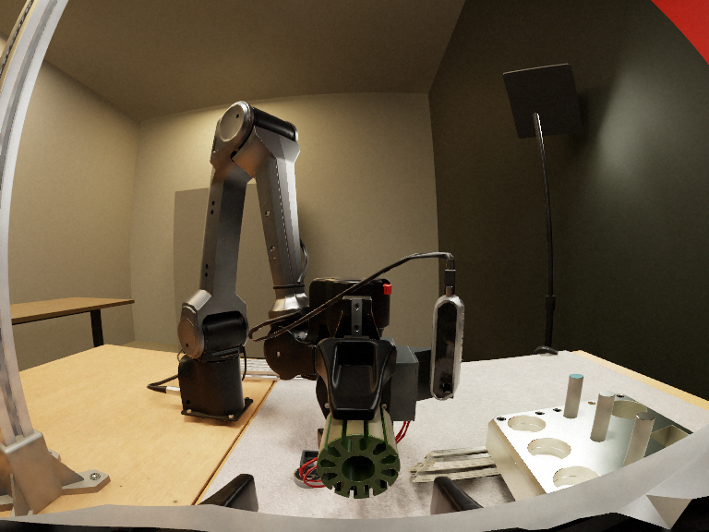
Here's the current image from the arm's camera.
Of the spot at pixel (647, 186) and the green ribbed cylinder at (359, 462), the camera is farther from the spot at pixel (647, 186).
In this image, the depth of the spot at pixel (366, 366) is roughly 21.3 cm.
Looking through the camera, the spot at pixel (274, 267) is about 35.5 cm away.
